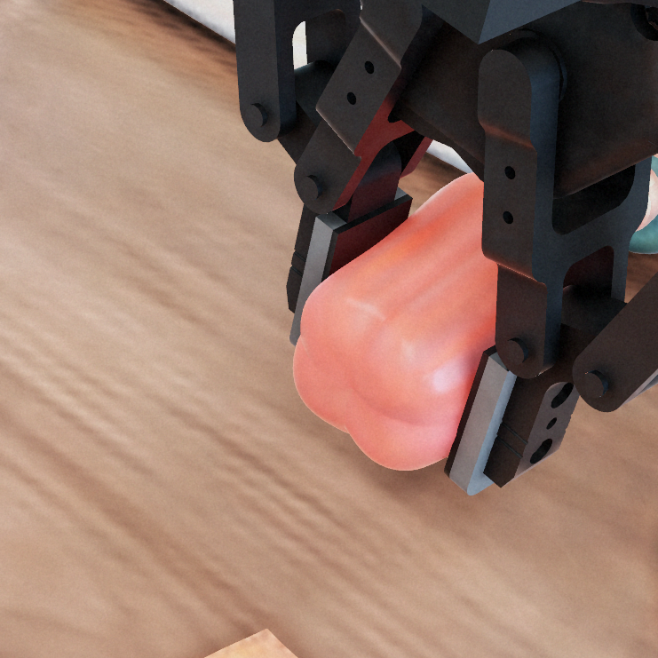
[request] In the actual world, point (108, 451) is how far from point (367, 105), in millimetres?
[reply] 104 millimeters
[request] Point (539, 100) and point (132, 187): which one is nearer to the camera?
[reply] point (539, 100)
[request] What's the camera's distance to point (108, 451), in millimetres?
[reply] 449 millimeters
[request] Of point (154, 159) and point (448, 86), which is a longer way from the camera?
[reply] point (154, 159)
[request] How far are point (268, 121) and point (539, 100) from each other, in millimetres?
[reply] 80 millimeters
